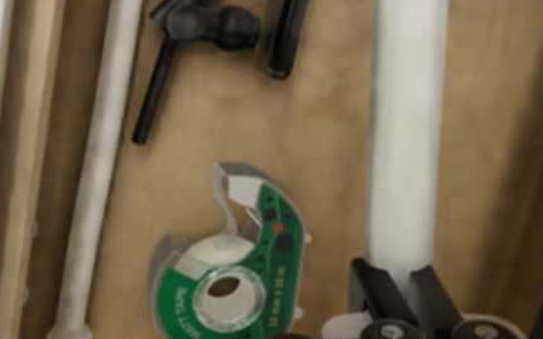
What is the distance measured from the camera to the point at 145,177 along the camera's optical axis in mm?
305

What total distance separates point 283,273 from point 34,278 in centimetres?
11.9

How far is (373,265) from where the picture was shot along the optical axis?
158 millimetres

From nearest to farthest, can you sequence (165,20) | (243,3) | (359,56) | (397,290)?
(397,290) < (165,20) < (243,3) < (359,56)

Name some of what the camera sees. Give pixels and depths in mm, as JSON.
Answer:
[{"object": "green tape dispenser", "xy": [237, 327], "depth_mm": 312}, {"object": "white wrapped stick", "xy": [421, 65], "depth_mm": 144}]

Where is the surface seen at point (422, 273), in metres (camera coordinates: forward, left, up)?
(0.155, -0.036, -0.025)

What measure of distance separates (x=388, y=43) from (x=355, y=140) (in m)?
0.186

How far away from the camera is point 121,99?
282mm

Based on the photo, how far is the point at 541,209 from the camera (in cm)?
37.1

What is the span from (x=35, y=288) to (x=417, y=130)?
0.226m

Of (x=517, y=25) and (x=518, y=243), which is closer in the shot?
(x=517, y=25)

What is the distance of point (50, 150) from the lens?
29.0 centimetres

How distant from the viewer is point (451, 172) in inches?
13.72

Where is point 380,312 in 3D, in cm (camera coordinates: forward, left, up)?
(13.6, -2.3, -3.0)

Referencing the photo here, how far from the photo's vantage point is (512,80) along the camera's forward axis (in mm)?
343

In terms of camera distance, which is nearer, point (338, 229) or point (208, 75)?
point (208, 75)

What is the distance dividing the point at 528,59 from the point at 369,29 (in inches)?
3.62

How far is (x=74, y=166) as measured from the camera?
0.968 ft
